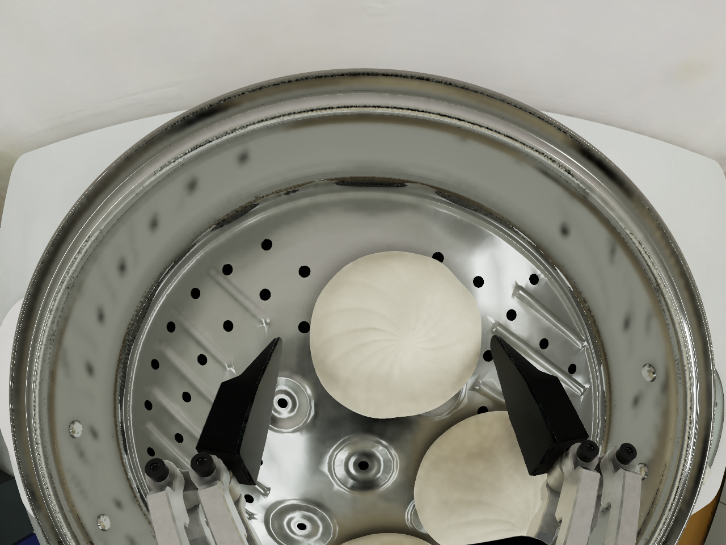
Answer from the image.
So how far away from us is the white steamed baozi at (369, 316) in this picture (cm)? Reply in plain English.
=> From the viewpoint of this photo, the white steamed baozi at (369, 316) is 11.2cm away.
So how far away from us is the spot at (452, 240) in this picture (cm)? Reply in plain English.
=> From the viewpoint of this photo, the spot at (452, 240) is 16.1cm away.
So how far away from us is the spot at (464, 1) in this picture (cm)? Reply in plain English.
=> From the viewpoint of this photo, the spot at (464, 1) is 21.4cm away.
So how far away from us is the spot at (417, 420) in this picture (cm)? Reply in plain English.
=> From the viewpoint of this photo, the spot at (417, 420) is 15.1cm away.
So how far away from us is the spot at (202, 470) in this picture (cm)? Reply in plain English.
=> From the viewpoint of this photo, the spot at (202, 470) is 6.7cm away.
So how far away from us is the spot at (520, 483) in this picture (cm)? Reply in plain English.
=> From the viewpoint of this photo, the spot at (520, 483) is 10.4cm away.
